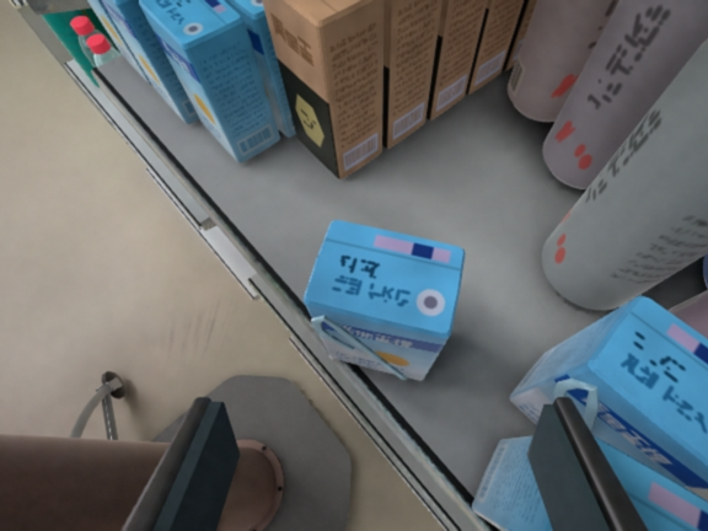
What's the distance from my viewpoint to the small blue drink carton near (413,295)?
13.2 cm.

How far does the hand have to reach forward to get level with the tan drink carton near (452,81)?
22.9 cm.

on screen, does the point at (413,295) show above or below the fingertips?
Above.

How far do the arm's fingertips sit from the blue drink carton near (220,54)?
20.1 cm.

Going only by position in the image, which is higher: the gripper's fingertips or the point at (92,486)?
The gripper's fingertips.

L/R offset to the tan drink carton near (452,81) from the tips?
Right 4.9 cm.

